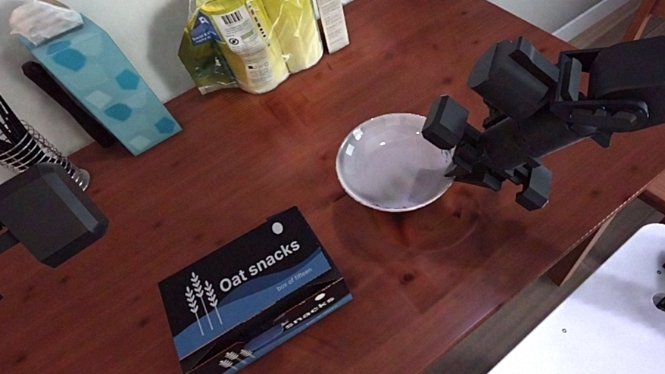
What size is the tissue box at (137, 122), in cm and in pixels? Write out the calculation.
Real size ~ 11.0 cm
Endpoints: (115, 135), (165, 107)
Size in pixels = sqrt((165 - 115)**2 + (135 - 107)**2) = 57 px
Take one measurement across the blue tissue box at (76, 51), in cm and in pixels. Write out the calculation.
Real size ~ 11.1 cm
Endpoints: (54, 75), (100, 28)
Size in pixels = sqrt((100 - 54)**2 + (75 - 28)**2) = 66 px
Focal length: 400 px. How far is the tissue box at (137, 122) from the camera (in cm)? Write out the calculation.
Depth = focal length * real size / size in pixels = 400 * 11.0 / 57 = 77.2 cm
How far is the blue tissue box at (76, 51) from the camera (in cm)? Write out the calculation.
Depth = focal length * real size / size in pixels = 400 * 11.1 / 66 = 67.3 cm
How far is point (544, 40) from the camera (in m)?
0.86
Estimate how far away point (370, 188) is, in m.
0.60
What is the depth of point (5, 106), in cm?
64.2
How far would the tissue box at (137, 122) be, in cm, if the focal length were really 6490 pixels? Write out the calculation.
Depth = focal length * real size / size in pixels = 6490 * 11.0 / 57 = 1252.5 cm
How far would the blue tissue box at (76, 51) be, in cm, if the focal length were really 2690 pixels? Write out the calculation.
Depth = focal length * real size / size in pixels = 2690 * 11.1 / 66 = 452.4 cm
